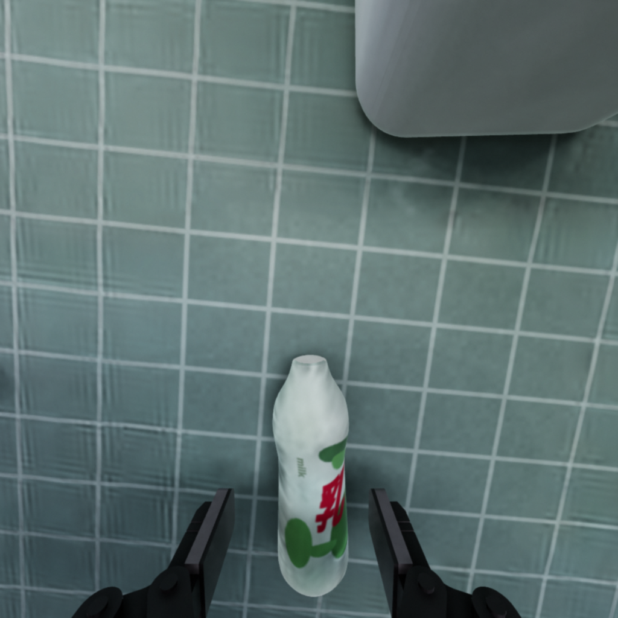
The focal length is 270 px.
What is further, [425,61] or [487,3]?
[425,61]

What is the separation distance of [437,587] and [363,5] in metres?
0.211

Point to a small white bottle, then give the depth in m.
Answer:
[309,465], 0.123 m

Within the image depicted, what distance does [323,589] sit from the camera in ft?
0.425

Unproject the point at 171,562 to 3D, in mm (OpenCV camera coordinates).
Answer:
(-50, 92, 98)

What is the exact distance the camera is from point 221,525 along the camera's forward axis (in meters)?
0.112

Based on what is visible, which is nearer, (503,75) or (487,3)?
(487,3)

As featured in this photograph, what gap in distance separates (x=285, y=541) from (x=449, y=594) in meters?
0.076

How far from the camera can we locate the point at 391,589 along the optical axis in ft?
0.317

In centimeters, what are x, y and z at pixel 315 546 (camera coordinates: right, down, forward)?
(0.3, 11.2, 12.7)

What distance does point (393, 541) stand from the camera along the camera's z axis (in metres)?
0.102

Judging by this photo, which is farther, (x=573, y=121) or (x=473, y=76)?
(x=573, y=121)

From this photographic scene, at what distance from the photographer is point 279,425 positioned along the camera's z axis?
4.98 inches

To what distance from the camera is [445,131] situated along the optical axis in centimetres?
12.9

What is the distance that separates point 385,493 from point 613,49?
18.0cm

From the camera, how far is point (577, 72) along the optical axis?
93 millimetres

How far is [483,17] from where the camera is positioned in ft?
0.236

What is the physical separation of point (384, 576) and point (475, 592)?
35mm
